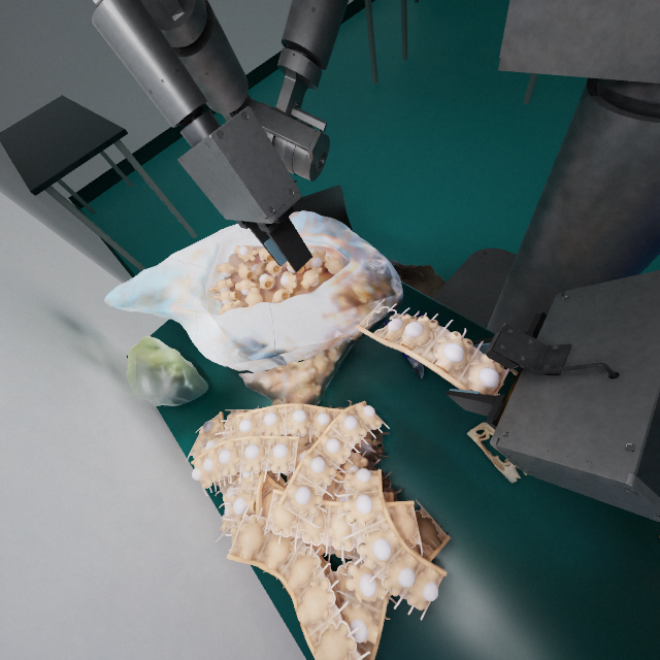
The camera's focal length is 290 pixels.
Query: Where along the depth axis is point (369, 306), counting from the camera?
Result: 18.2 in
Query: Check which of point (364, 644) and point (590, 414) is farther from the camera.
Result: point (364, 644)
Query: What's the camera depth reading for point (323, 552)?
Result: 16.0 in
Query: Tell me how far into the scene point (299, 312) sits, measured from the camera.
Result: 19.0 in
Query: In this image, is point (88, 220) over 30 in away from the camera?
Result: yes
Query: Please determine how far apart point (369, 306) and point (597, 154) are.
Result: 11.8 in
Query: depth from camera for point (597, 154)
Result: 11.6 in
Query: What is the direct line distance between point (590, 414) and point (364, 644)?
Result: 14.0 in
